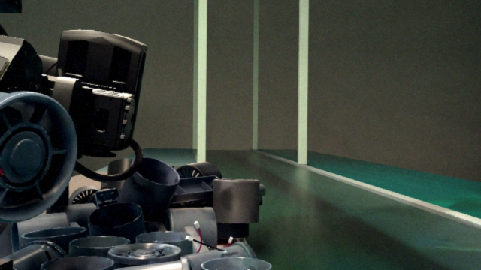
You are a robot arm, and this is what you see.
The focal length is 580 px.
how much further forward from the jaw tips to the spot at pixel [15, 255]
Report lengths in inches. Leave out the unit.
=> 10.3
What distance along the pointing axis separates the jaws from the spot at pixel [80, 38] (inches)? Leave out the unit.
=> 13.5
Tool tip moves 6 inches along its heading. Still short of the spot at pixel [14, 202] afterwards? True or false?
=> False
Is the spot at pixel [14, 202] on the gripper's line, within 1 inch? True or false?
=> False
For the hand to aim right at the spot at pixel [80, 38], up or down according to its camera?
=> up
